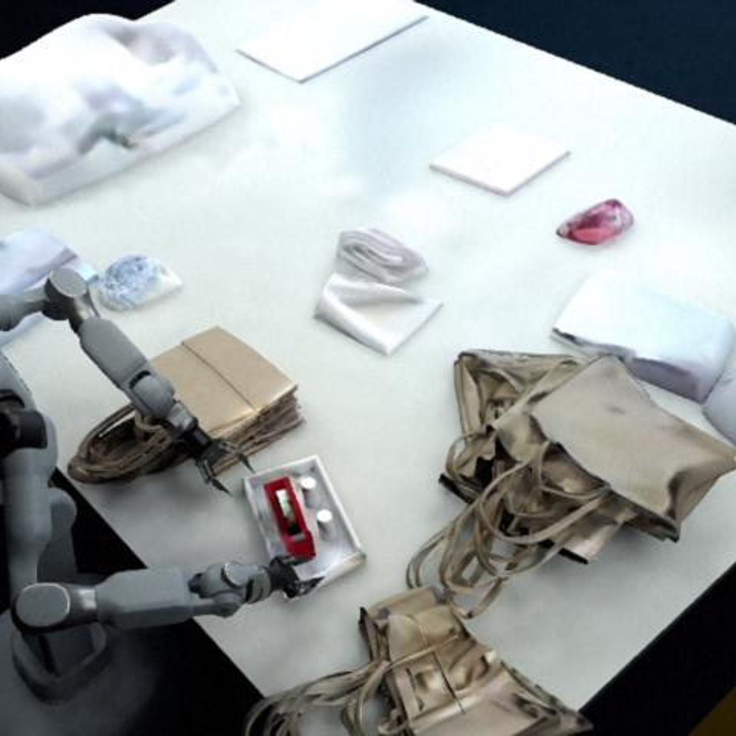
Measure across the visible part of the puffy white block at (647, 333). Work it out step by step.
Real size ≈ 41.7 cm
Edges: (570, 300), (723, 365)
Size in the image = √((723 − 570)² + (365 − 300)²) = 166 px
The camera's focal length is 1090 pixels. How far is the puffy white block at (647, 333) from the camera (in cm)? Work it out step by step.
Depth = focal length × real size / size in the image = 1090 × 41.7 / 166 = 273.8 cm
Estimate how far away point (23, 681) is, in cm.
293.2
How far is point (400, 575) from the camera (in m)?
2.411
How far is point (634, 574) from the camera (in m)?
2.329
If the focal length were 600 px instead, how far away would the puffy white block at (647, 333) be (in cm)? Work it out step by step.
Depth = focal length × real size / size in the image = 600 × 41.7 / 166 = 150.7 cm
